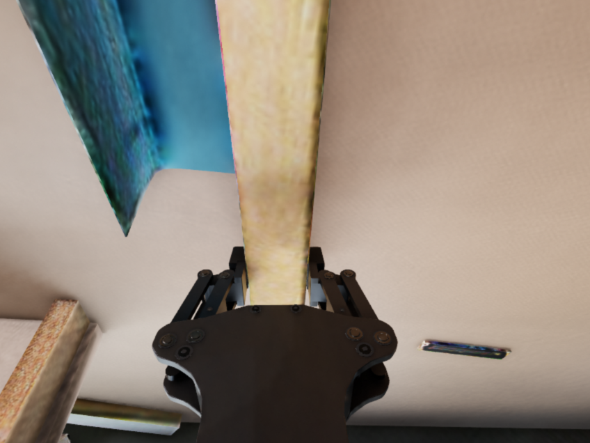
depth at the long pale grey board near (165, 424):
0.453 meters.
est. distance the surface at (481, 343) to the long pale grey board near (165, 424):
0.421 meters.
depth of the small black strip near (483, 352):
0.353 meters.
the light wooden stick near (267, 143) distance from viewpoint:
0.119 meters.
